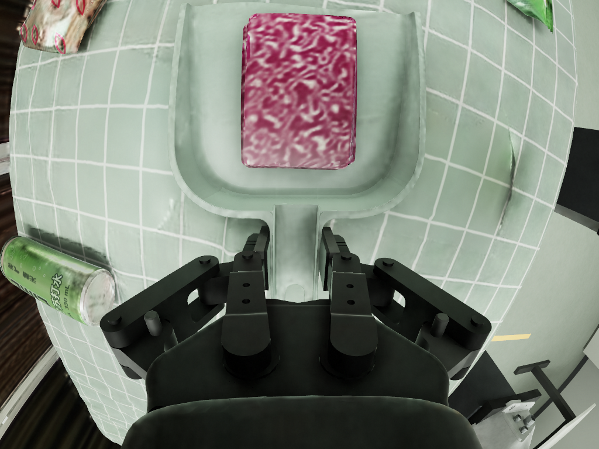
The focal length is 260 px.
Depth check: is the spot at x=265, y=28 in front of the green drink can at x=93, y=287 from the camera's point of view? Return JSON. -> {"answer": true}
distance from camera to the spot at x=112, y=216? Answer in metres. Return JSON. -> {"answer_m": 0.183}
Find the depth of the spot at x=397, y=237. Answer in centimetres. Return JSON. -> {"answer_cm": 19.1}
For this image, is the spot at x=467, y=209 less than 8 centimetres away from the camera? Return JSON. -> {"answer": false}
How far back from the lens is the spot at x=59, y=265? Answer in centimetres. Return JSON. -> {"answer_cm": 16.1}
